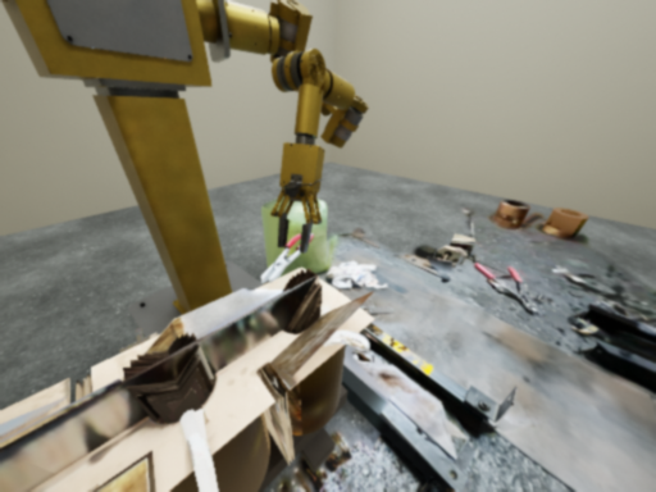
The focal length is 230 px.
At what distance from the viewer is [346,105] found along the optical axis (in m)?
0.63

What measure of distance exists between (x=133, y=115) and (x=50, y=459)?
2.020 ft

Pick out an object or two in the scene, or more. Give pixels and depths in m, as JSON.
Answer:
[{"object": "dark grey steel channel", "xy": [431, 461], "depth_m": 0.507}, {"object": "rust-stained grey metal slab", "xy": [386, 386], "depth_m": 0.639}]

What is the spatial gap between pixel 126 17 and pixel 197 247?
55.2cm

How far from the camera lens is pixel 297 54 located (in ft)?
1.51

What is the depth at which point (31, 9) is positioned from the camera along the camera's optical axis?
0.39 m

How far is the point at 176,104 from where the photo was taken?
0.58 metres

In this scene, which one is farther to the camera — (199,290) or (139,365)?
(199,290)

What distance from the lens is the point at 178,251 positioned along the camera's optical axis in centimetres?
71.5

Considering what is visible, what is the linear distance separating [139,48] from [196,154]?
234mm

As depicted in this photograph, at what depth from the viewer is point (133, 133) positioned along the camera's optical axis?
54.0 cm

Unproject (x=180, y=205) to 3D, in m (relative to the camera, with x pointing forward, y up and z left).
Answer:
(0.672, 0.117, 0.431)

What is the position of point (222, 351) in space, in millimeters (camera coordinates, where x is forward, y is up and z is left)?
(350, -160, 160)

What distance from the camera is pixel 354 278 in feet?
3.62

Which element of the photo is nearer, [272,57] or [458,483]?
[458,483]

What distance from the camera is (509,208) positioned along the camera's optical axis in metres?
1.71

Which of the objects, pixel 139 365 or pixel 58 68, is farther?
pixel 58 68

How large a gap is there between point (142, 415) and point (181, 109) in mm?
657
